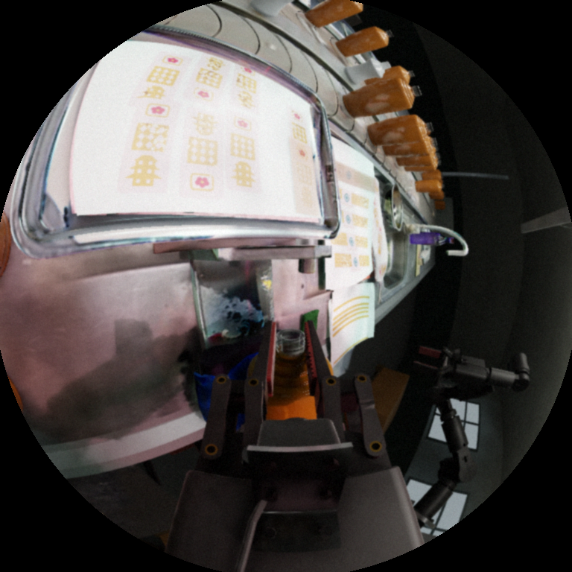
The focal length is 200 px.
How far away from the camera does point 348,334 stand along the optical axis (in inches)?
17.61

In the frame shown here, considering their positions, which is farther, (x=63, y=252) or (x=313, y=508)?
(x=63, y=252)

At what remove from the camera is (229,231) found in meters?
0.15

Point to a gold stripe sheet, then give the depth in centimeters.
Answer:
(360,299), 49.3 centimeters

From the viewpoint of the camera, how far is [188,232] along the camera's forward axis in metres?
0.13

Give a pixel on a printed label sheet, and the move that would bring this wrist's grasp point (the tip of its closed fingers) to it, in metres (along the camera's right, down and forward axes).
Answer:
(195,110), offset (-0.086, -0.203, -0.063)

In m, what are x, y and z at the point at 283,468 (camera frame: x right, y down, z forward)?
(-0.001, 0.048, 0.038)

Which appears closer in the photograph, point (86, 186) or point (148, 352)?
point (86, 186)

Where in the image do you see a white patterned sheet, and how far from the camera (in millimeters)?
(369, 181), 417 millimeters

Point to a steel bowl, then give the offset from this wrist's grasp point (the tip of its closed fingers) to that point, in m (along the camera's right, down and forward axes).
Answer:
(395, 194), offset (0.394, -0.379, 0.424)

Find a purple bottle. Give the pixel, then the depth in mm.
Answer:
(436,241), 803 mm

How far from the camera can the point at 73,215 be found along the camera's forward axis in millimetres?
78

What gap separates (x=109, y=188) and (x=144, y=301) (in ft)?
0.38

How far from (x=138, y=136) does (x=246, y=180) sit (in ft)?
0.35

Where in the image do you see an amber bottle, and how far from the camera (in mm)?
(382, 100), 274 mm

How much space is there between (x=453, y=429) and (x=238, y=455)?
2.491 ft

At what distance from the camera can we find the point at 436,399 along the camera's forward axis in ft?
1.52

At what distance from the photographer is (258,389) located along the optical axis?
0.10 m

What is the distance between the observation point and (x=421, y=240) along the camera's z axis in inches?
33.80

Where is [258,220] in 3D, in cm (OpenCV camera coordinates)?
(-2.8, -6.6, 19.4)

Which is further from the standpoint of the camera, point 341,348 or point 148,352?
point 341,348

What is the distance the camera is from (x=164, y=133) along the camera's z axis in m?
0.11

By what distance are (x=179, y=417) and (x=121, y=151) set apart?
29.2 cm
